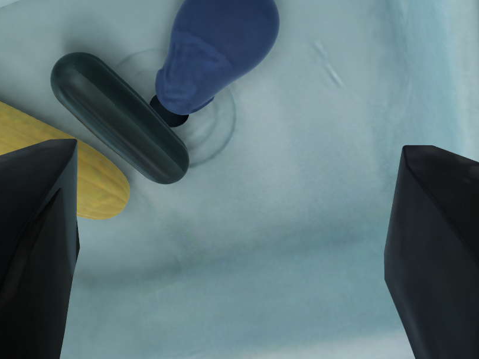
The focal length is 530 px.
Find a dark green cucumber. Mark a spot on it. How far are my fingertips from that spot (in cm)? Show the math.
Where the fingertips would meet: at (237, 206), depth ≈ 8.8 cm
Dark green cucumber: at (95, 105), depth ≈ 19.8 cm
Ahead = object depth - fingertip depth = 19.8 - 8.8 = 11.0 cm
Right of the fingertips ≈ -4.9 cm
Down from the fingertips ≈ -2.2 cm
Total distance = √(ahead² + right² + down²) = √(11.0² + (-4.9)² + (-2.2)²) = 12.2 cm
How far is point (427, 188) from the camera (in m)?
0.07
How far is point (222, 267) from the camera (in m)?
0.27
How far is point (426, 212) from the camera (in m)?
0.07
